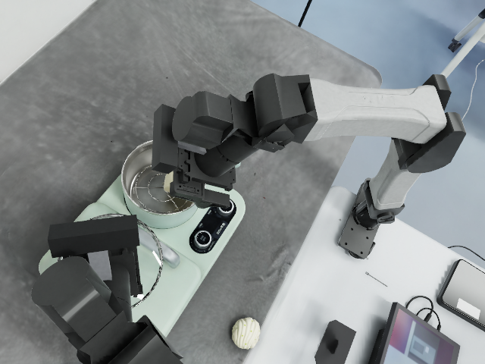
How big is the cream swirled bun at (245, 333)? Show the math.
Actual span ≈ 5.3 cm
Endpoints: (232, 333), (259, 333)
Span in the image = 259 - 232 = 27 px
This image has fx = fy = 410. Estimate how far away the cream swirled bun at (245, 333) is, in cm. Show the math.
Distance from the camera = focal length × actual span / span in the image = 410 × 5.3 / 27 = 80.5 cm
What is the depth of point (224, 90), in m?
1.047
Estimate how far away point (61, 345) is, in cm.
73.8
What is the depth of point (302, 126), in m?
0.485
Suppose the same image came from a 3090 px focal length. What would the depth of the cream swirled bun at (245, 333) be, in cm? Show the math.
Distance from the camera = focal length × actual span / span in the image = 3090 × 5.3 / 27 = 606.6 cm
